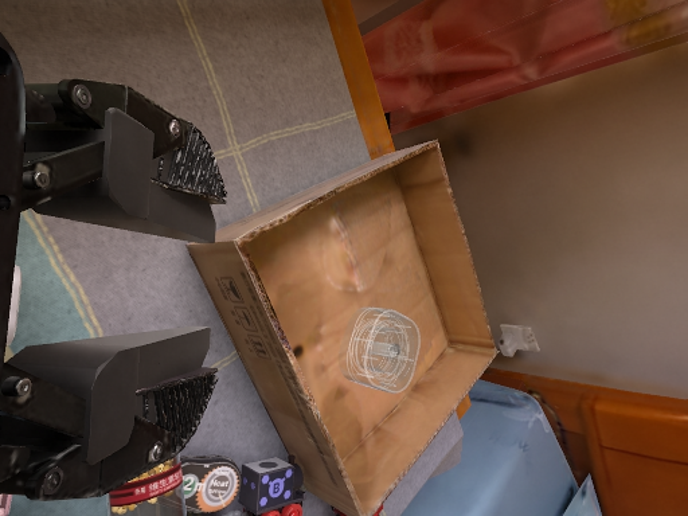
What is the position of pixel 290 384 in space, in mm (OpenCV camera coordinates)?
(-38, 90, 314)

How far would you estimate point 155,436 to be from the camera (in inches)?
5.33

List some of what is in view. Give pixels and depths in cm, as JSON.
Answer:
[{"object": "clear plastic container", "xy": [383, 362], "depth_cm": 40.0}, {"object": "brown cardboard box", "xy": [317, 273], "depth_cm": 39.6}]

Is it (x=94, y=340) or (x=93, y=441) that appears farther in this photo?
(x=94, y=340)

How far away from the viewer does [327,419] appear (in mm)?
401

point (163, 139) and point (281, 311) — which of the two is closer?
point (163, 139)

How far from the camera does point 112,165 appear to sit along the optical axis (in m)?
0.11

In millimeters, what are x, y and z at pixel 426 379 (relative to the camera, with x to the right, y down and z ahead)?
(91, 135, 488)

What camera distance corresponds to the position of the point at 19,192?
0.07 meters

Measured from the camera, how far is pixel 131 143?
120 millimetres

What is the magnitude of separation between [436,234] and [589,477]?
91.9 centimetres

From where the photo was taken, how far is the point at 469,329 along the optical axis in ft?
1.67

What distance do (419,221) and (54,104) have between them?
0.41 meters

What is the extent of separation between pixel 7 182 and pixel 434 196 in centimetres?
41.8

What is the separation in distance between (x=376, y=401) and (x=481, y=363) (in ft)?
0.42

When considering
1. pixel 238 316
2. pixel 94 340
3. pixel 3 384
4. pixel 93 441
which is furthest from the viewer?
pixel 238 316

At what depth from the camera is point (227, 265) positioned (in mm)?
295

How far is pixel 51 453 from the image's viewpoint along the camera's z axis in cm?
10.5
